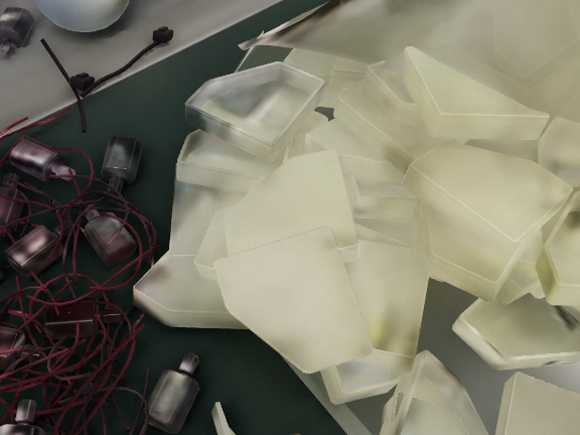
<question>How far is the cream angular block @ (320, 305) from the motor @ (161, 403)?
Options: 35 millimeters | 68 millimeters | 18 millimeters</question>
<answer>68 millimeters</answer>
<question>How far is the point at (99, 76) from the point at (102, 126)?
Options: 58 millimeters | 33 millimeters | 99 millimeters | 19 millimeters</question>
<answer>33 millimeters</answer>
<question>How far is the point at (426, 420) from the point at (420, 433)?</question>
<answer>6 millimeters</answer>
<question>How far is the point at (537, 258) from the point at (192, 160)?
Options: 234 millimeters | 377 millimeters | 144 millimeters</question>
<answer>144 millimeters</answer>
